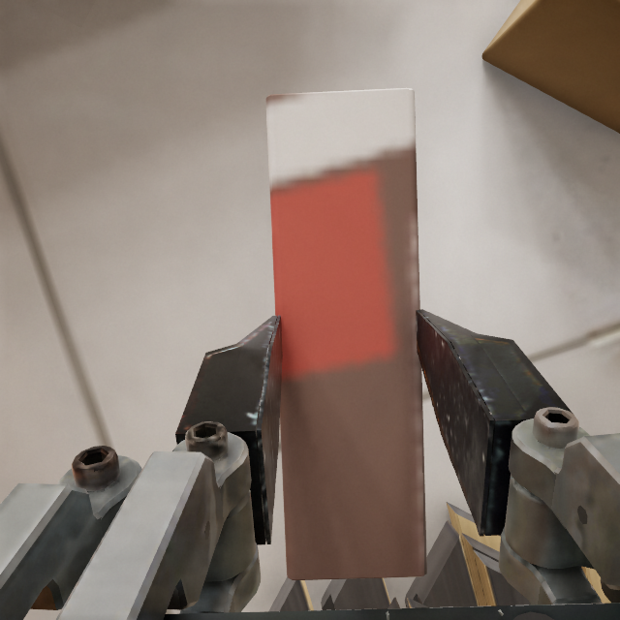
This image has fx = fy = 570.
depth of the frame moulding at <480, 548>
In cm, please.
21.6 cm.
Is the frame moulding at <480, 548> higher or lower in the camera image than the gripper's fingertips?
In the camera image, the frame moulding at <480, 548> appears lower than the gripper's fingertips.
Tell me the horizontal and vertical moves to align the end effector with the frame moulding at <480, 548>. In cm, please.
Approximately 5.6 cm right and 11.1 cm down.
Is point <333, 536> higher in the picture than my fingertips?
No.
